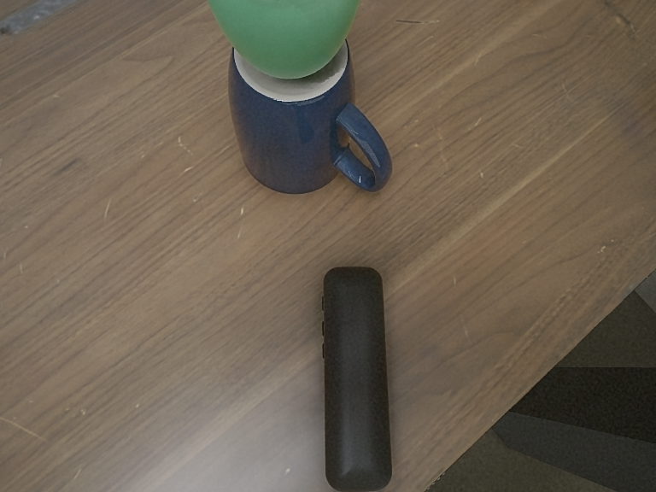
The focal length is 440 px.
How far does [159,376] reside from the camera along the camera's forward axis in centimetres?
28.9

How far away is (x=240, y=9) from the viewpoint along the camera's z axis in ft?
0.564

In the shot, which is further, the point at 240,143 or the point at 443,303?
the point at 443,303

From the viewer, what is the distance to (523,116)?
14.04 inches

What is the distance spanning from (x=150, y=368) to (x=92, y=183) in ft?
0.470

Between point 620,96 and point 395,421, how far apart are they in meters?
0.324

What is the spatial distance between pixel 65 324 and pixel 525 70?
406 mm

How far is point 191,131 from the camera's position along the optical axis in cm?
33.8

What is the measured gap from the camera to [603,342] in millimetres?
1188

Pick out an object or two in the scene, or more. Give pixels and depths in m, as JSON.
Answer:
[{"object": "black tv remote", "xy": [358, 362], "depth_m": 0.276}, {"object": "mug", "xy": [296, 126], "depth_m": 0.244}]

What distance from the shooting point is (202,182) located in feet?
1.072

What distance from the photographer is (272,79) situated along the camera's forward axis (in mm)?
235

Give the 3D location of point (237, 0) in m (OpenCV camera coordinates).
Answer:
(-0.035, -0.096, 0.170)

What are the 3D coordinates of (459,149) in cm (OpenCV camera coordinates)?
(10.5, -7.6, 34.5)

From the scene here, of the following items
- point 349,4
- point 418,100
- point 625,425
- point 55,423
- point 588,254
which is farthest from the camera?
point 625,425

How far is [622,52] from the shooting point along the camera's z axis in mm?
379

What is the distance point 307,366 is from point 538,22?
0.352 m

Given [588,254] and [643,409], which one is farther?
[643,409]
